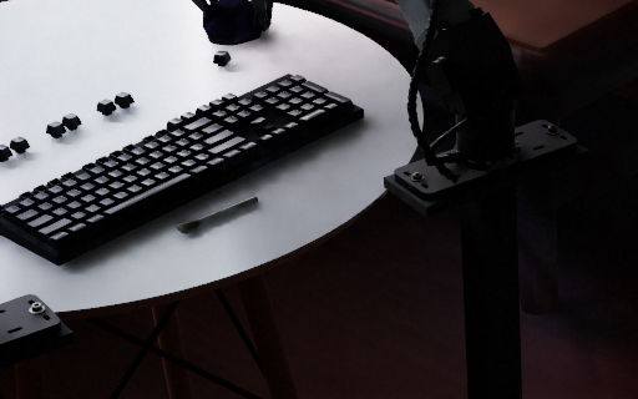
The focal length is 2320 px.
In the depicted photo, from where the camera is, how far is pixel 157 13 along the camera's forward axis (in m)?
2.945

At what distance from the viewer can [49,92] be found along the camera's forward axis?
9.050ft

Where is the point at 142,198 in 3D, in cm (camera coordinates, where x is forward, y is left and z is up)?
(245.1, 18.6, 0.1)

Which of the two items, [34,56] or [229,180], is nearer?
[229,180]

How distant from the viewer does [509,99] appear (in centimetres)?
245.5

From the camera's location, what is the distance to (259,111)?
261.4 centimetres

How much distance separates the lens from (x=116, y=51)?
284.9 cm

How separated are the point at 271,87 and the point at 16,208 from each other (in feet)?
1.210

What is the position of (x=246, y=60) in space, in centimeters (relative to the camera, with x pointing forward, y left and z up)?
(280.2, 8.8, 16.8)

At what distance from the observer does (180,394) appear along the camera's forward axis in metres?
3.125

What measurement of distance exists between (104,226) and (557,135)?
1.654ft

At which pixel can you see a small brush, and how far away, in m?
(186, 226), 2.428 m

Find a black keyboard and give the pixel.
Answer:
[99,215]

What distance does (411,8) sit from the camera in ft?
8.078

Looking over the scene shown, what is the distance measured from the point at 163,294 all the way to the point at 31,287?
14.0 cm

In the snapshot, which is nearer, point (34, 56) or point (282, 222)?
point (282, 222)

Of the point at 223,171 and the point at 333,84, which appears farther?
the point at 333,84

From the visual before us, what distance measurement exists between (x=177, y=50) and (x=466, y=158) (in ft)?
1.695

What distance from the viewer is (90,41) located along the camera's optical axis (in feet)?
9.452
